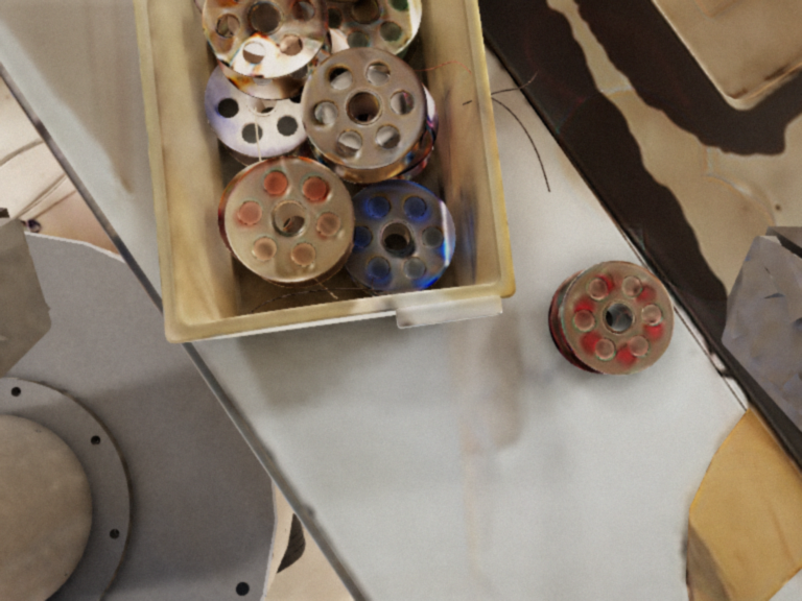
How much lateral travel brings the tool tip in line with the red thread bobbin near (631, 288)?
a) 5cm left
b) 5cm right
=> b
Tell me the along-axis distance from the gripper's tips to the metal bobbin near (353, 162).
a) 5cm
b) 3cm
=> a
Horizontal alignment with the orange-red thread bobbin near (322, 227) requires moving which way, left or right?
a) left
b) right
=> a
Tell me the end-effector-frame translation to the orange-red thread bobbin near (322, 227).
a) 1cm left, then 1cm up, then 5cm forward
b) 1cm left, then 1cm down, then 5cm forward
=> b
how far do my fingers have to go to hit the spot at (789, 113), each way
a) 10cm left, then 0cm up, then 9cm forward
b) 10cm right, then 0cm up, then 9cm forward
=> b
